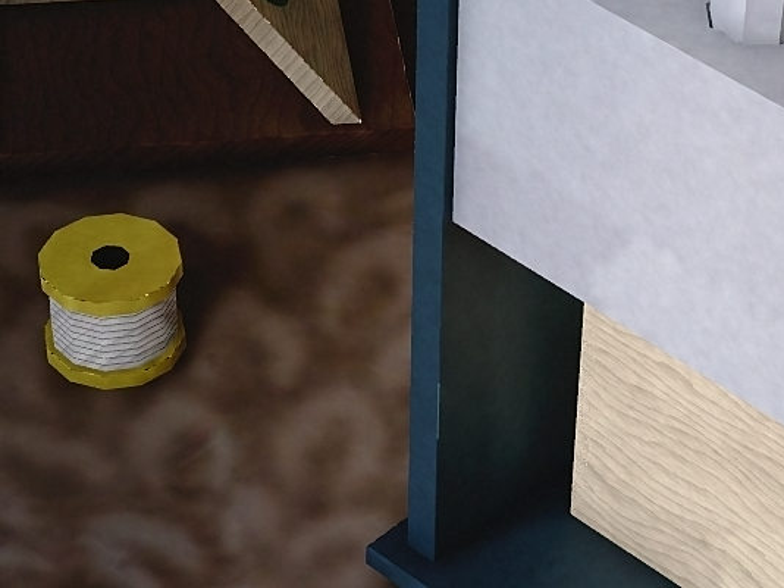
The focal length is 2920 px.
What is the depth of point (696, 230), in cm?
76.7
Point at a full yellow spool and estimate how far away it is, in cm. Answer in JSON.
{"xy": [118, 296], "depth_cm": 95.8}
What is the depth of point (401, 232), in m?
1.055
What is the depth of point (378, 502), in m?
0.947
